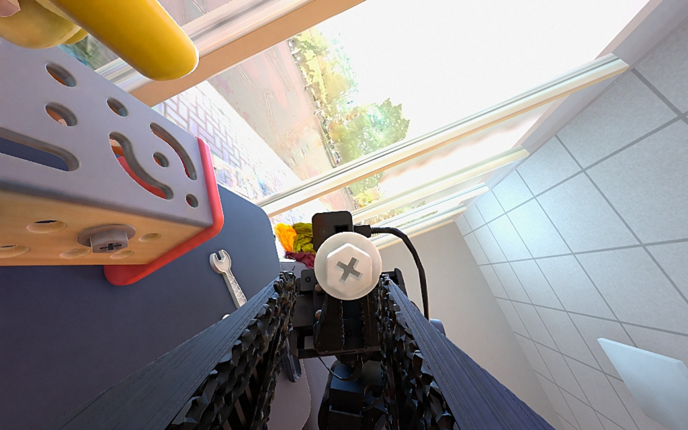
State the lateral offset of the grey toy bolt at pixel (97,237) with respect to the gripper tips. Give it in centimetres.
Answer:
19.3 to the left
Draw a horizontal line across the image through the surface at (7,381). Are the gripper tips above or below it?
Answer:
above
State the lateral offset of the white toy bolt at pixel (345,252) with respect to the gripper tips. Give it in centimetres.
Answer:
0.3 to the right
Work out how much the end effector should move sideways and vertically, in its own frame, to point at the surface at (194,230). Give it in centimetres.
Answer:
16.8 to the left, then 5.9 down
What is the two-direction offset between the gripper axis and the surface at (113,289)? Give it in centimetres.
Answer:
28.4 to the left, then 13.7 down
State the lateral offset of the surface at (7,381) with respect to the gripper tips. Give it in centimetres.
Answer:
27.2 to the left
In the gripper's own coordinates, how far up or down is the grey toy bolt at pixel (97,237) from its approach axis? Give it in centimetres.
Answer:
2.6 down
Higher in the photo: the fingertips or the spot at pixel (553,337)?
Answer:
the fingertips
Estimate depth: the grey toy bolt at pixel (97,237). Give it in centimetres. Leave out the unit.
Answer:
17.6
